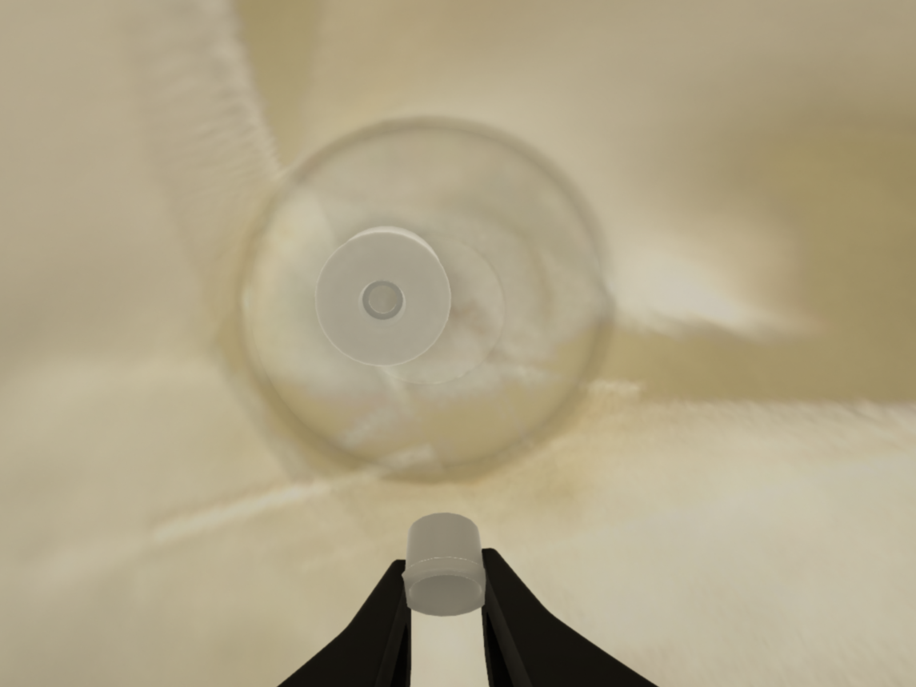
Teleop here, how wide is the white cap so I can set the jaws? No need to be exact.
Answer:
about 6 centimeters
